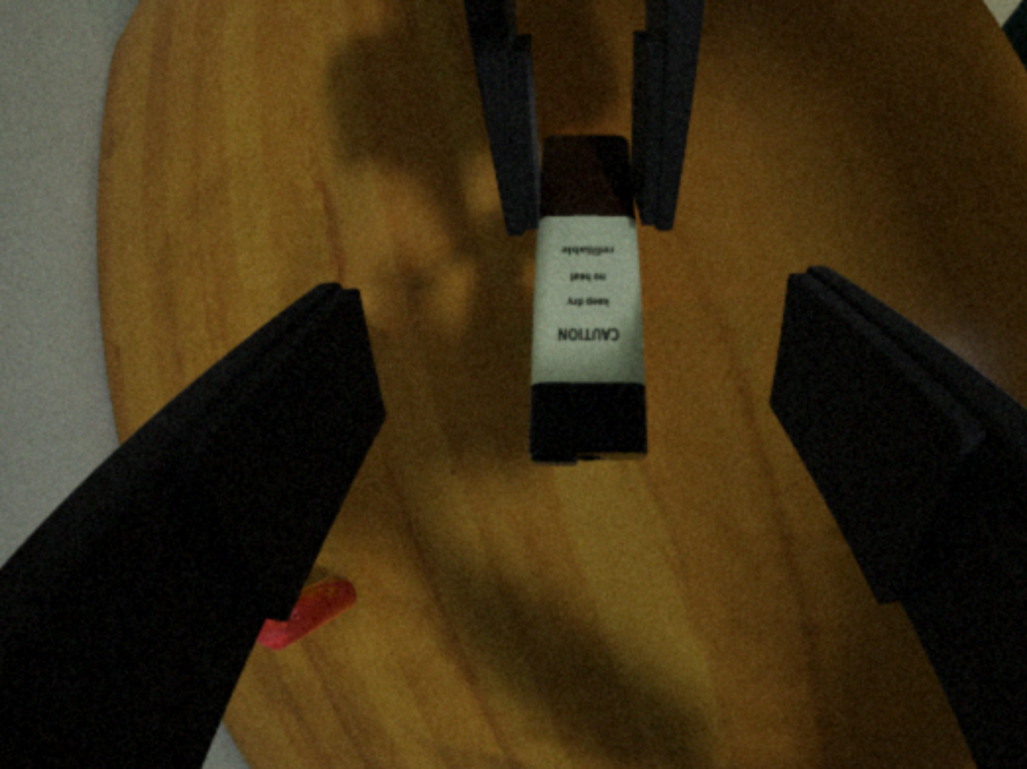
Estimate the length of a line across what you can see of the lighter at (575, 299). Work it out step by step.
True span ~ 2.3 cm
Edge pixels: (533, 299), (640, 299)
Apparent span = 640 - 533 = 107 px
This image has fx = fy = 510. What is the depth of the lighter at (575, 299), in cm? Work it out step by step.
Distance = focal length * true span / apparent span = 510 * 2.3 / 107 = 11.0 cm
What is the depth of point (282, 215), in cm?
31.8
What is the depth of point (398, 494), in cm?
28.3
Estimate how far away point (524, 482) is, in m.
0.26
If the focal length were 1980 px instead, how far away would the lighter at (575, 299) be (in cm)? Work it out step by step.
Distance = focal length * true span / apparent span = 1980 * 2.3 / 107 = 42.6 cm
